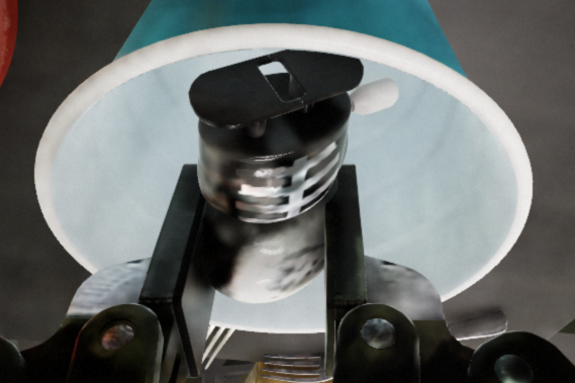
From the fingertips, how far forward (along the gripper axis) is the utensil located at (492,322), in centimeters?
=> That'd be 14.2 cm.
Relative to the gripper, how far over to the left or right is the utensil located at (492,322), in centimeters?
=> 12.7 cm right, approximately.
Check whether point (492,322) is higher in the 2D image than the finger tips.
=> No.
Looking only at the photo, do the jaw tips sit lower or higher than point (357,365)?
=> In the photo, the jaw tips appear higher than point (357,365).
